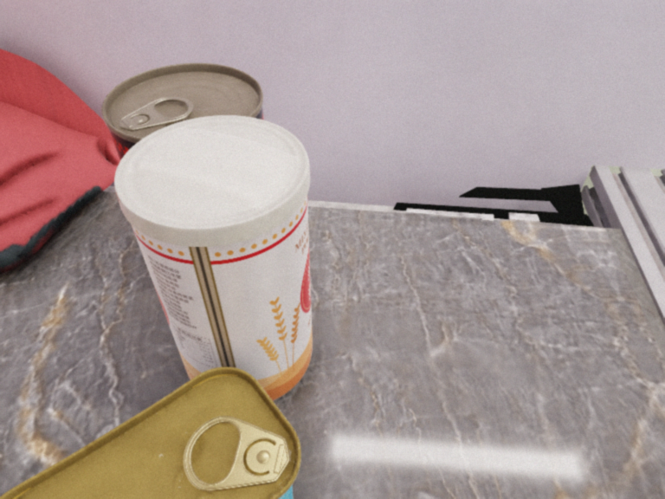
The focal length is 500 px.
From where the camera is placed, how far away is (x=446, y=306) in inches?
10.96

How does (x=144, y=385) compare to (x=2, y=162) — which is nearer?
(x=144, y=385)

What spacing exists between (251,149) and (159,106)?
0.291 ft

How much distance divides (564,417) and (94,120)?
35.3 cm

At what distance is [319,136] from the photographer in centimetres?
37.2

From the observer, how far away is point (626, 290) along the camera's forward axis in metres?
0.288

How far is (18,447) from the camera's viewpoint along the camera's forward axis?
0.723 ft

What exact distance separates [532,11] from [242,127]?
21.2 centimetres

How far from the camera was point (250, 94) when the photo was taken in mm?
243

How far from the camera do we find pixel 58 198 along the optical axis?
12.41 inches

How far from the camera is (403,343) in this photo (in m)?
0.261

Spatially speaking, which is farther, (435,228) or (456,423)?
(435,228)

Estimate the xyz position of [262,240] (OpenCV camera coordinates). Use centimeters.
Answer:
(-2.3, -0.3, 16.2)

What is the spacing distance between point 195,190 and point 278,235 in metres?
0.030

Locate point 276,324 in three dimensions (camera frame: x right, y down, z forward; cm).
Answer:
(-2.2, 3.0, 19.6)

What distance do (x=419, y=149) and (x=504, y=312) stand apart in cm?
14.9

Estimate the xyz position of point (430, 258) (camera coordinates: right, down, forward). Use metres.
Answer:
(0.060, 0.006, 0.304)

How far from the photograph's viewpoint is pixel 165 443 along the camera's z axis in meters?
0.174

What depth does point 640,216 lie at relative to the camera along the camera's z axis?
0.340m

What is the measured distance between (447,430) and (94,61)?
327 millimetres

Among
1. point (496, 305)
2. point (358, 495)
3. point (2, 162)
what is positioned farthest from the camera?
point (2, 162)

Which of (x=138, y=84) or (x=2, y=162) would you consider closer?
(x=138, y=84)

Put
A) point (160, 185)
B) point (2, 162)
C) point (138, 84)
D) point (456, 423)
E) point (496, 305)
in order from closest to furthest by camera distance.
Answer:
point (160, 185), point (456, 423), point (138, 84), point (496, 305), point (2, 162)
